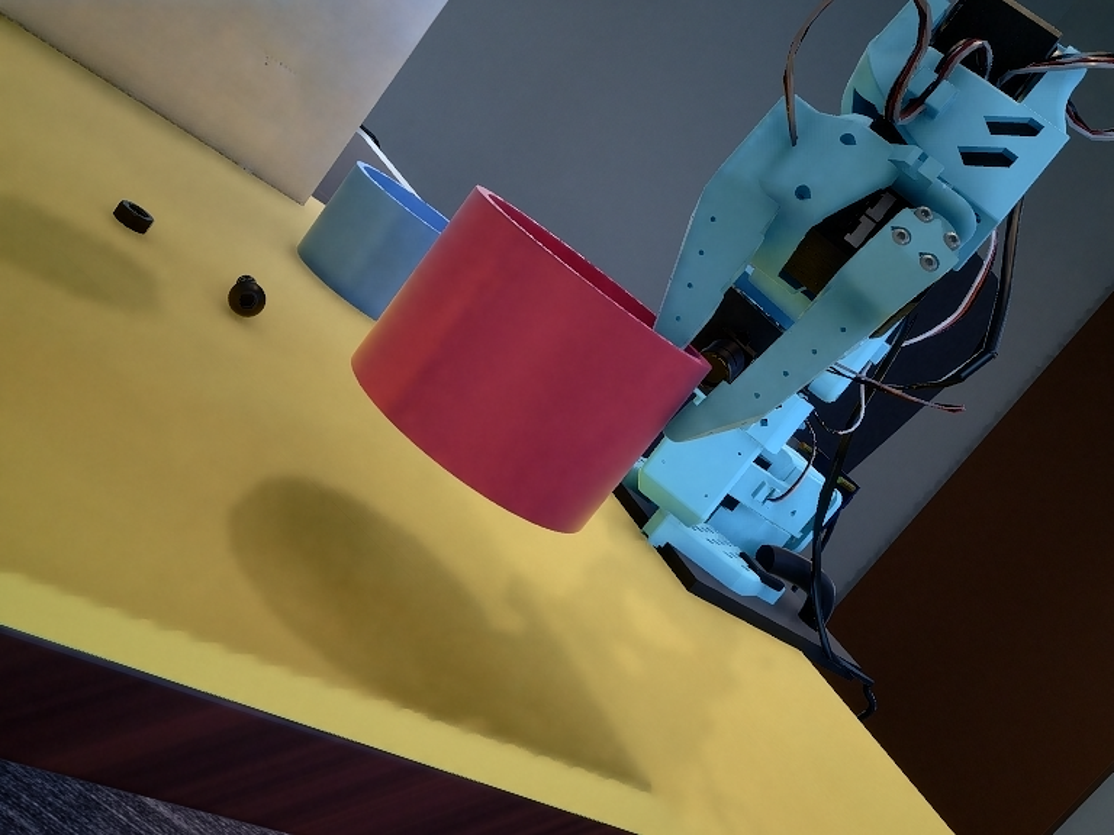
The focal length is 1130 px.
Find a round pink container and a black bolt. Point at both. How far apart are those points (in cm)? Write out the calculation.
Round pink container: pixel (549, 434), depth: about 27.8 cm
Black bolt: pixel (250, 305), depth: about 42.3 cm
Gap in the image plane: about 12.2 cm
Depth gap = 42.3 - 27.8 = 14.5 cm
Total distance = sqrt(gap in the image plane^2 + depth gap^2) = sqrt(12.2^2 + 14.5^2) = 18.9 cm
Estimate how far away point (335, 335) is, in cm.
49.3
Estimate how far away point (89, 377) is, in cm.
29.6
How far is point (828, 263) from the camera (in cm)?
31.5
